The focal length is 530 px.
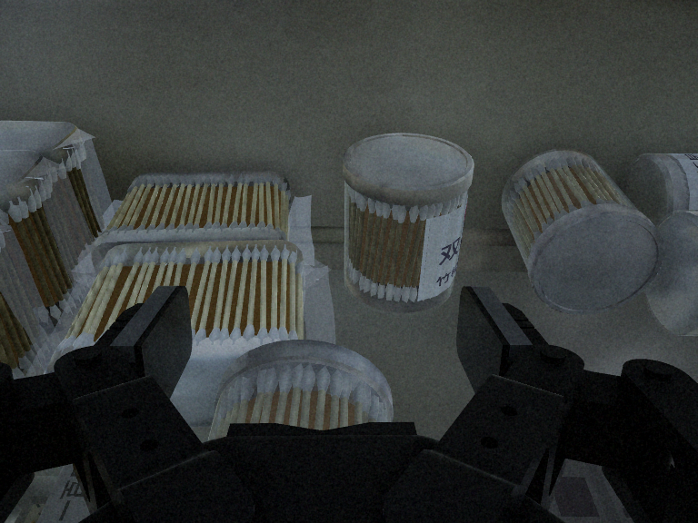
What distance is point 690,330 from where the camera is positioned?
23.5cm

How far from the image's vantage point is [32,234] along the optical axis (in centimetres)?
22.3

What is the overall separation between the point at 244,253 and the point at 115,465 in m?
0.17

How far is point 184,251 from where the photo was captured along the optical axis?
0.788 feet

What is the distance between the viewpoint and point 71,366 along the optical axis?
10.2 cm

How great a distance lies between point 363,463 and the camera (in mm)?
79

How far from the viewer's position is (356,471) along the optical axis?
78 millimetres

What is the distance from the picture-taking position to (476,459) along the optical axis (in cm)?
7.2

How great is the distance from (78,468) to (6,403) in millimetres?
18

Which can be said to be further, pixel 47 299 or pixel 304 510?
pixel 47 299

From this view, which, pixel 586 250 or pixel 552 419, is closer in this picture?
pixel 552 419

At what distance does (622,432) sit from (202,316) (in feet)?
0.49

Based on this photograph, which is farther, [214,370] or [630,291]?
[630,291]

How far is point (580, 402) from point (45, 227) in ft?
0.73

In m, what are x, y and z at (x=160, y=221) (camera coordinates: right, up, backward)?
(-0.095, 0.020, -0.269)

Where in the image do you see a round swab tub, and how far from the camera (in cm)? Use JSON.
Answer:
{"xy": [410, 252], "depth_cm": 23.9}

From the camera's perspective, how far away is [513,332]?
0.12 m

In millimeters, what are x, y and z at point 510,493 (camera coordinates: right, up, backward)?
(19, -27, -63)
